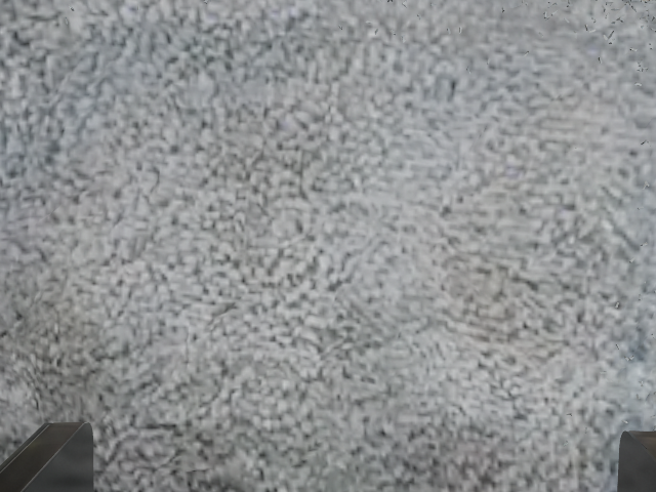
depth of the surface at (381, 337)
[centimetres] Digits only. 19.3
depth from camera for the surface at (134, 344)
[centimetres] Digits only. 19.2
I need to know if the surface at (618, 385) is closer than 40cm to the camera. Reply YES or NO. YES
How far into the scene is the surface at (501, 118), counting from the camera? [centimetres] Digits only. 18.4
